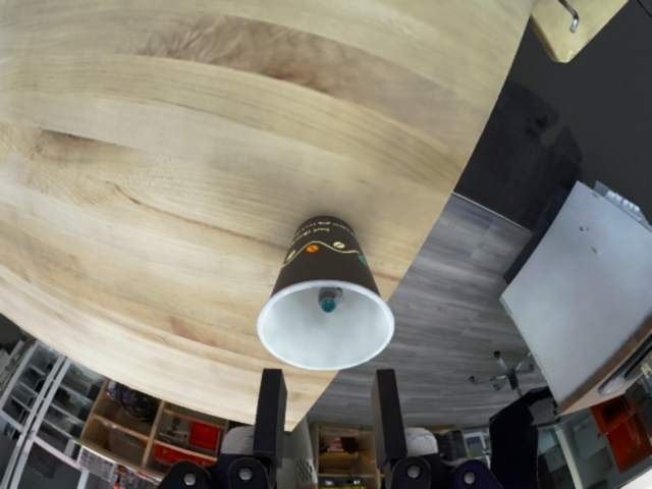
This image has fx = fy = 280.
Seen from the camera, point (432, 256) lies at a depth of 1346 mm.
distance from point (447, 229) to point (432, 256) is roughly 161 mm
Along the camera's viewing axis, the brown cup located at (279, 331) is 201 mm out.
